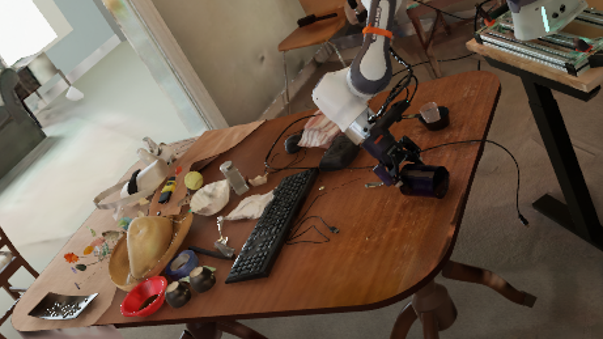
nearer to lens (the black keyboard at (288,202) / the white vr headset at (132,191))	The black keyboard
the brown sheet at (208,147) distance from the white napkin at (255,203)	0.64 m
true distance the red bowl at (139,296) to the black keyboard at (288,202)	0.50 m
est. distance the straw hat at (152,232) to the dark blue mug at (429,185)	0.84 m
